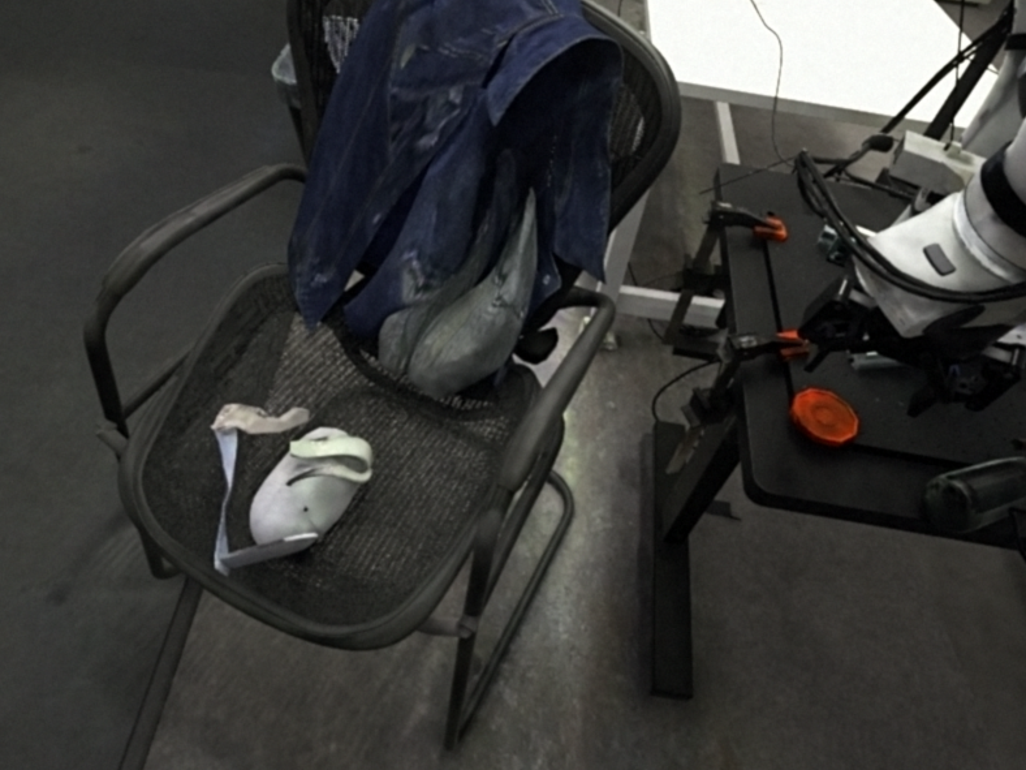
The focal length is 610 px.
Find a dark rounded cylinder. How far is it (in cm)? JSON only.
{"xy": [1022, 487], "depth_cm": 53.5}
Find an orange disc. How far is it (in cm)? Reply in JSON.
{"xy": [815, 424], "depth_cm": 58.6}
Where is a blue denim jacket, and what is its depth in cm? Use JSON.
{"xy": [521, 69], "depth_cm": 63.2}
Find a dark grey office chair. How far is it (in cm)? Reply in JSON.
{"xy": [180, 533], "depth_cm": 78.6}
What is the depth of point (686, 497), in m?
1.098
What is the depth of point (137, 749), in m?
0.980
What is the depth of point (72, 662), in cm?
105.1
